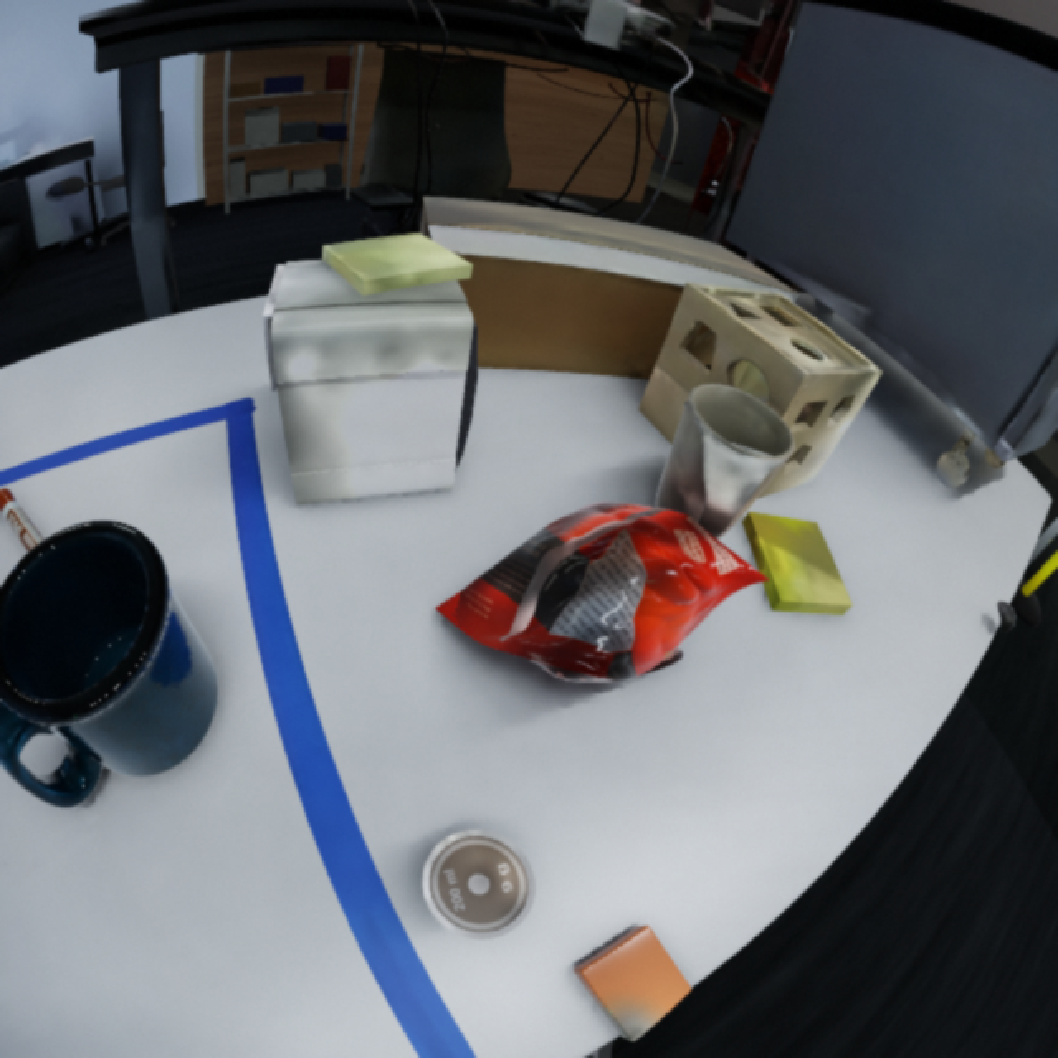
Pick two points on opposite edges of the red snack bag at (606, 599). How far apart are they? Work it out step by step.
Physical span: about 10.6 cm
Edge pixels: (550, 524), (658, 669)
Span in pixels = sqrt((658 - 550)^2 + (669 - 524)^2) = 181 px
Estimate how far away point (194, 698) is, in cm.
20.4
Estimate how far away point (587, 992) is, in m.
0.174
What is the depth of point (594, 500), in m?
0.397
